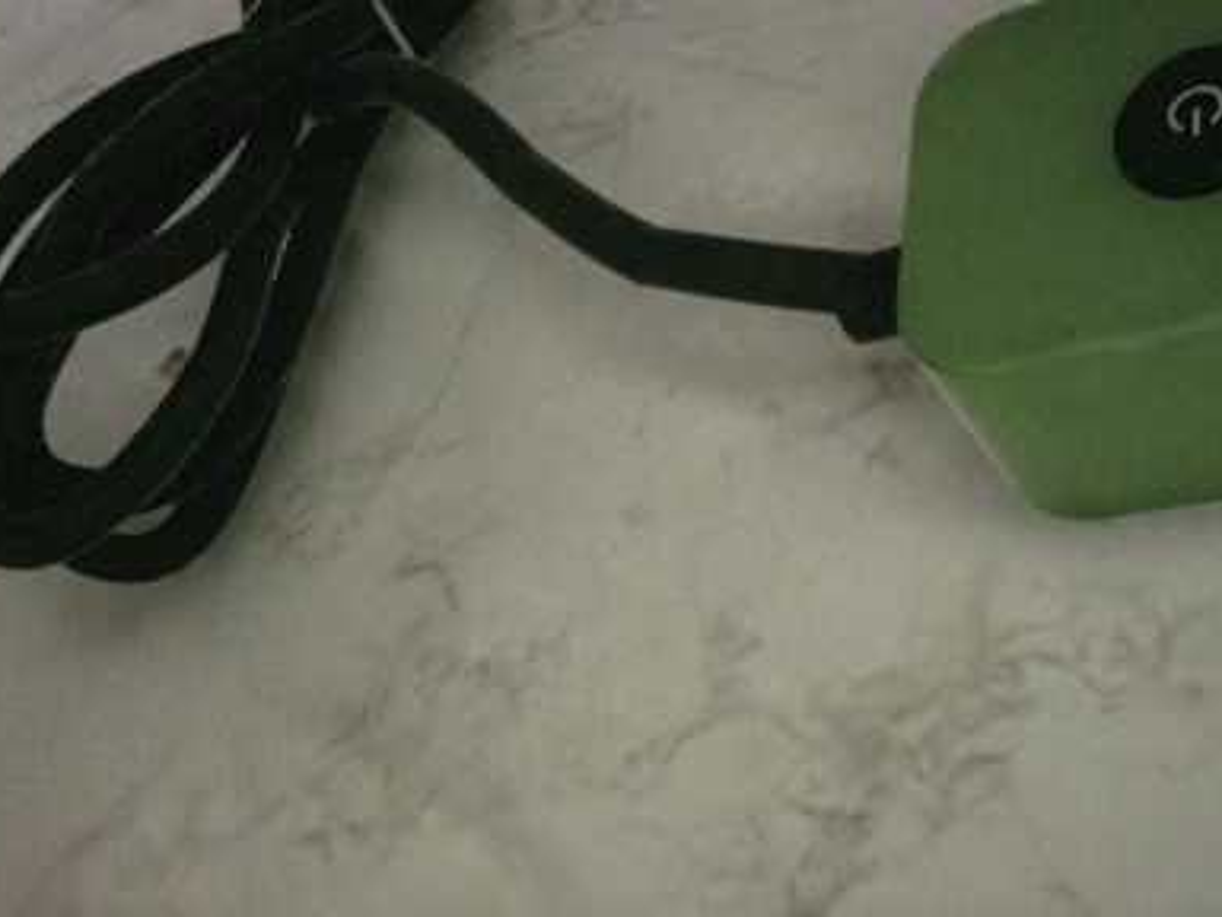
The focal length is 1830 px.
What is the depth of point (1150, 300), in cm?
16.3
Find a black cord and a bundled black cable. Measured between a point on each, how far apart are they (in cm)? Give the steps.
Black cord: at (475, 135), depth: about 23.4 cm
Bundled black cable: at (84, 275), depth: about 23.9 cm
Gap in the image plane: about 5.5 cm
Depth gap = 23.9 - 23.4 = 0.5 cm
Distance = sqrt(gap in the image plane^2 + depth gap^2) = sqrt(5.5^2 + 0.5^2) = 5.5 cm
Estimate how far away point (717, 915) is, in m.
0.19
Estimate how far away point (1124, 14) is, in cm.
18.2
